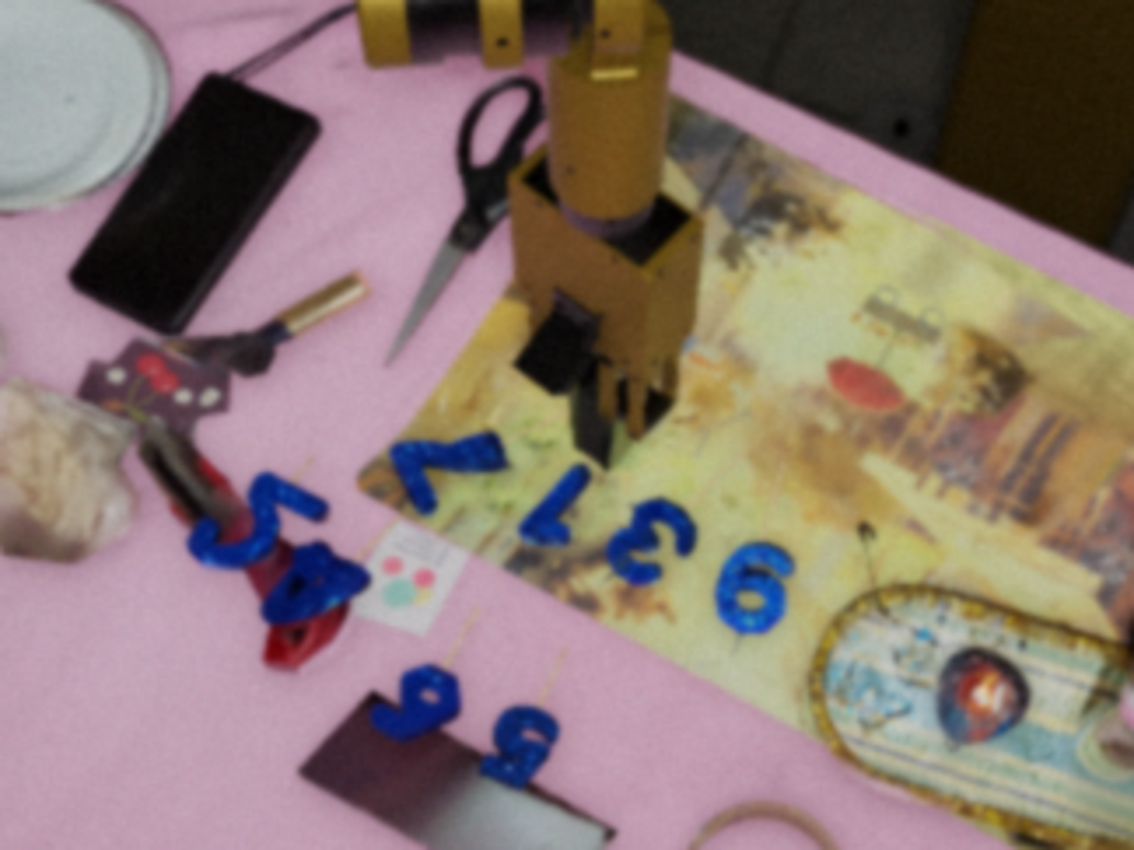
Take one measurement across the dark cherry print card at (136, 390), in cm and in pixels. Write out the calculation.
True size ≈ 8.8 cm
Opposite edges: (77, 390), (230, 390)
Size in pixels = 230 - 77 = 153 px
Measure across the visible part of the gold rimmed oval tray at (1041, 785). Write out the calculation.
True size ≈ 11.8 cm
Opposite edges: (997, 824), (1055, 626)
Size in pixels = sqrt((1055 - 997)^2 + (824 - 626)^2) = 206 px
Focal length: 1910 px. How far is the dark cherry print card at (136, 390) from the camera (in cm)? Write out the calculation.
Distance = focal length * true size / size in pixels = 1910 * 8.8 / 153 = 109.9 cm
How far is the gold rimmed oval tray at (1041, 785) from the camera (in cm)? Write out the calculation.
Distance = focal length * true size / size in pixels = 1910 * 11.8 / 206 = 109.4 cm
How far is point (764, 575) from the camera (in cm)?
107.5
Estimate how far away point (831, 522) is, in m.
1.098
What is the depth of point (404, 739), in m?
1.021
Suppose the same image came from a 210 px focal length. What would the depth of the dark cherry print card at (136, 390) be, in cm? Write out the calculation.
Distance = focal length * true size / size in pixels = 210 * 8.8 / 153 = 12.1 cm
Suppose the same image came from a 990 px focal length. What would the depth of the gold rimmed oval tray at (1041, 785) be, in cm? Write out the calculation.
Distance = focal length * true size / size in pixels = 990 * 11.8 / 206 = 56.7 cm
